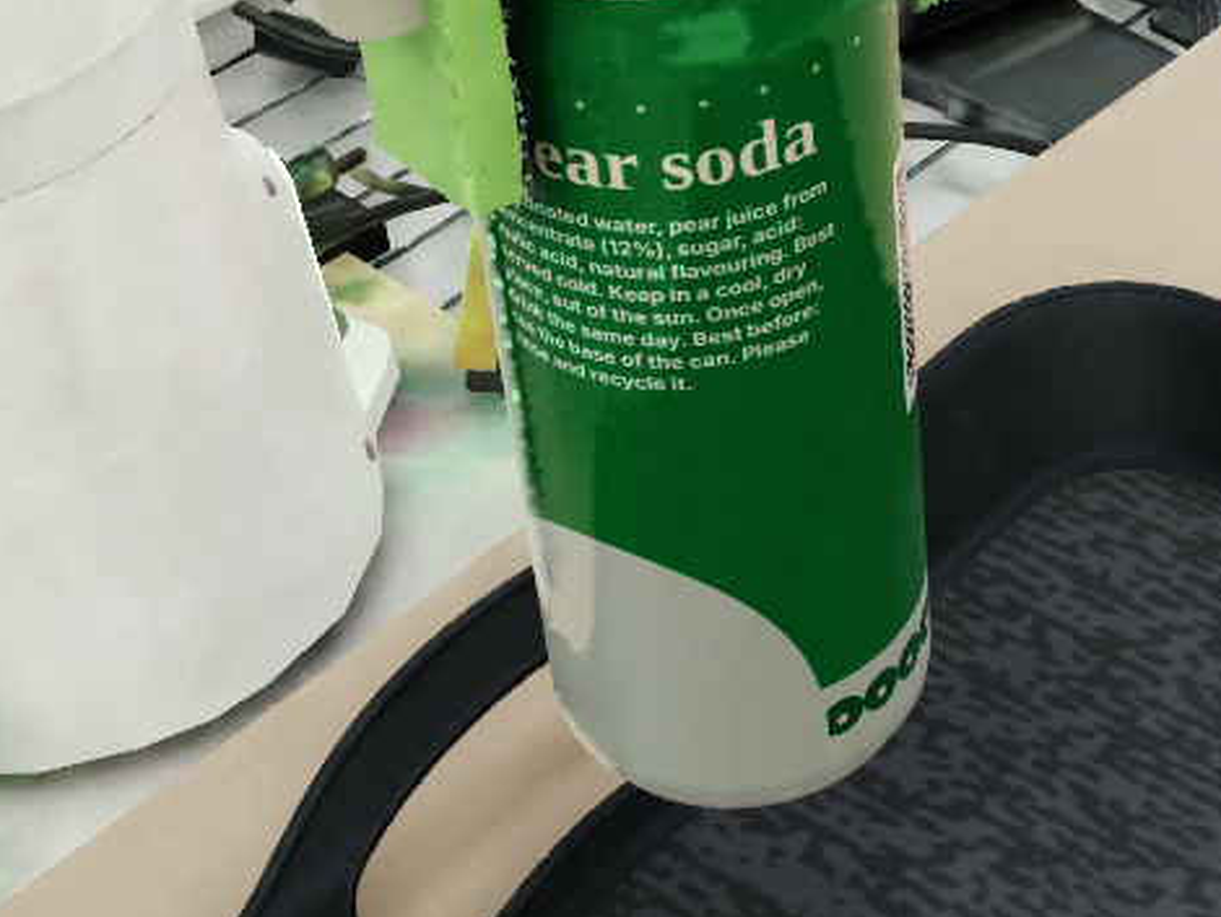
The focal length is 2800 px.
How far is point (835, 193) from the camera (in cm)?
31.9
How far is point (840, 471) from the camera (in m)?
0.341
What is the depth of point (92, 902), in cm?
43.7
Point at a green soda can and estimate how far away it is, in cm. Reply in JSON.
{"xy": [676, 531], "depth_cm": 33.9}
